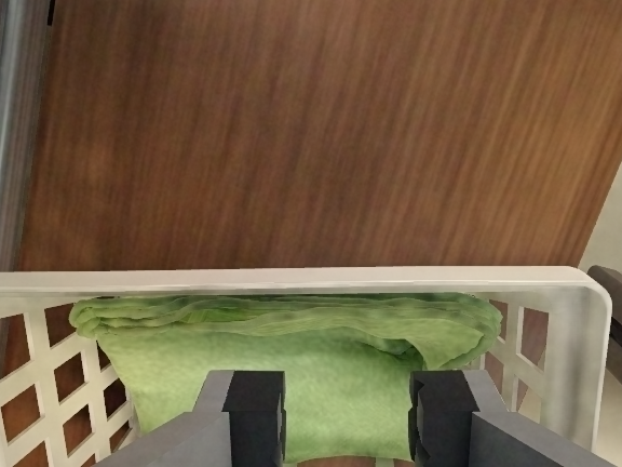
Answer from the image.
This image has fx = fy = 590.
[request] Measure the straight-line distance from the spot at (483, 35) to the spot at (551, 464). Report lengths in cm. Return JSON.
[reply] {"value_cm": 12.3}
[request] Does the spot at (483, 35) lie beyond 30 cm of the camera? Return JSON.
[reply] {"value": false}
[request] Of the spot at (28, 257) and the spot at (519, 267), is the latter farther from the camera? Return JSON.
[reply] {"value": false}
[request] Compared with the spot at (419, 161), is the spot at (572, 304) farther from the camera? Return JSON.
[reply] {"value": false}
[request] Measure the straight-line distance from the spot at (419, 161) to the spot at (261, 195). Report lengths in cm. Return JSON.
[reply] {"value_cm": 4.9}
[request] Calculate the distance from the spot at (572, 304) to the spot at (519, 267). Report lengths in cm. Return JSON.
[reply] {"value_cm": 1.7}
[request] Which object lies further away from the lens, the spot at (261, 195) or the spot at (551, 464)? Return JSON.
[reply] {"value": "spot at (261, 195)"}
